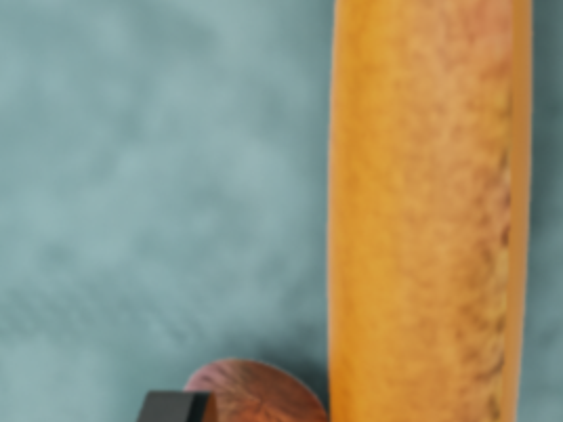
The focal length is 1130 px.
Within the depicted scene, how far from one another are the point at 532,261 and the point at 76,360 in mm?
78

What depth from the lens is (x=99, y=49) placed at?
0.562ft

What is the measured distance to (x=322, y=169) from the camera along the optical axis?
0.584 feet

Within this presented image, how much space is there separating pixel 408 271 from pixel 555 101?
41mm

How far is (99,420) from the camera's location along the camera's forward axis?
20.0 centimetres

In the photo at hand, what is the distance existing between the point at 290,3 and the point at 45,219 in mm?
53

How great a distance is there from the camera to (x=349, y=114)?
0.489 feet

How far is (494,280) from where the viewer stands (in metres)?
0.155

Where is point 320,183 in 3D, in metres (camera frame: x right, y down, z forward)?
(0.006, -0.004, 0.179)

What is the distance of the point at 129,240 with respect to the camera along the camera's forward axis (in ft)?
0.605

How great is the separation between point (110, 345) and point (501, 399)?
6.7 cm

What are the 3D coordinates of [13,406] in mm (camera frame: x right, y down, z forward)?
(-46, 33, 199)

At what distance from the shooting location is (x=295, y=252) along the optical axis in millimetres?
184

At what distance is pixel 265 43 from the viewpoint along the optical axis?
0.557 feet

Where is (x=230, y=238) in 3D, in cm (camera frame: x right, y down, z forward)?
(-0.8, 0.4, 18.4)

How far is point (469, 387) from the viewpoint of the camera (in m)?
0.161

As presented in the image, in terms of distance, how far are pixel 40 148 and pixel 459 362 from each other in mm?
72
